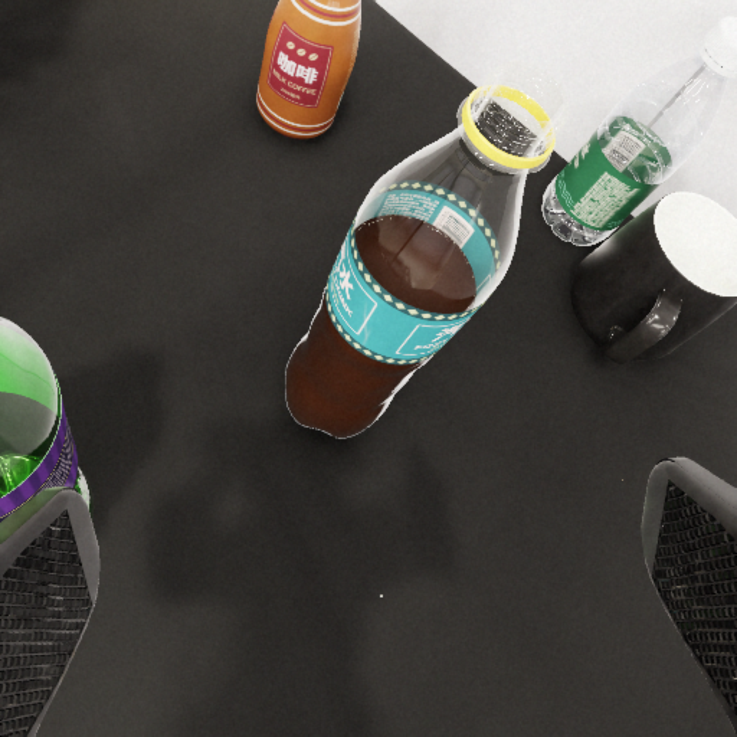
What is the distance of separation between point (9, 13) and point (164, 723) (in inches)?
17.95

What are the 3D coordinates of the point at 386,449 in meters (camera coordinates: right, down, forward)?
(0.011, 0.049, 0.397)

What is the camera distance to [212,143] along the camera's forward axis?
1.487 ft

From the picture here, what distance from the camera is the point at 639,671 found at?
1.272ft

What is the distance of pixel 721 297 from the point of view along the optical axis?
16.13 inches

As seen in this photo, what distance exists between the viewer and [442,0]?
0.534m

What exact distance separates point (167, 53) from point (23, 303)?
0.224 m

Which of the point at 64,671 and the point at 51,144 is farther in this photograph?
the point at 51,144

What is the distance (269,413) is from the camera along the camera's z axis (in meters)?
0.384

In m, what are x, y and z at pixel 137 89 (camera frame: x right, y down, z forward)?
(-0.159, -0.192, 0.453)

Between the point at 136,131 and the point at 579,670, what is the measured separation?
1.430ft

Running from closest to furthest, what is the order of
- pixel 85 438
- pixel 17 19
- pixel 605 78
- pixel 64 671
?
pixel 64 671, pixel 85 438, pixel 17 19, pixel 605 78

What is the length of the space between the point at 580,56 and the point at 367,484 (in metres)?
0.361

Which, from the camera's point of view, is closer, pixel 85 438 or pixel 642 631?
pixel 85 438

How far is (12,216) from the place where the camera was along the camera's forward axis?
387 millimetres

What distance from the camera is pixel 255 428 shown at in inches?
14.89

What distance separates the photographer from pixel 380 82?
52.9cm
